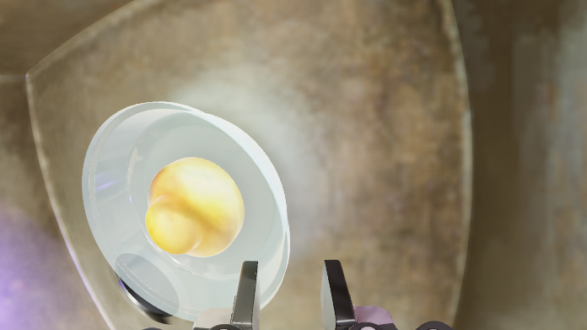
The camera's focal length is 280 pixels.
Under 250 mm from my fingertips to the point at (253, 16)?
yes
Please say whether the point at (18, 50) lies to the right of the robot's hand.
no
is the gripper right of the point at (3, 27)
yes
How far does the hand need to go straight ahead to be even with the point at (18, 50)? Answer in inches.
roughly 2.7 in
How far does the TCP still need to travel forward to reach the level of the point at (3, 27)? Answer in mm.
roughly 26 mm
